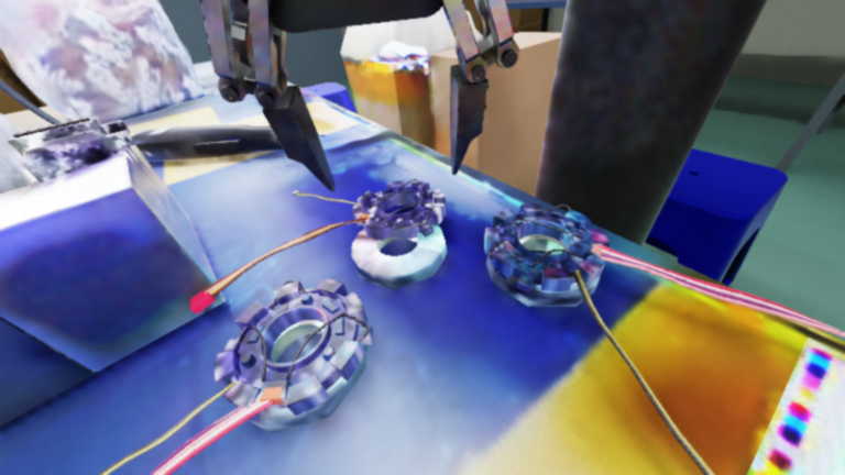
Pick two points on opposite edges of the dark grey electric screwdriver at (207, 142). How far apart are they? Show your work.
Real size: about 3.6 cm
Endpoints: (206, 125), (208, 158)
Apparent size = sqrt((208 - 206)^2 + (158 - 125)^2) = 33 px
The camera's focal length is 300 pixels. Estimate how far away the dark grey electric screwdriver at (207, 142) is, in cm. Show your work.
Distance = focal length * real size / apparent size = 300 * 3.6 / 33 = 32.7 cm
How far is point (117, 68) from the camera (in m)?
0.511
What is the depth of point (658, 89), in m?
0.218
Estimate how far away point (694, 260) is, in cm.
62.6
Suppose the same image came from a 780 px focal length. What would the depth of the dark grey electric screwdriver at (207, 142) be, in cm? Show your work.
Distance = focal length * real size / apparent size = 780 * 3.6 / 33 = 85.1 cm
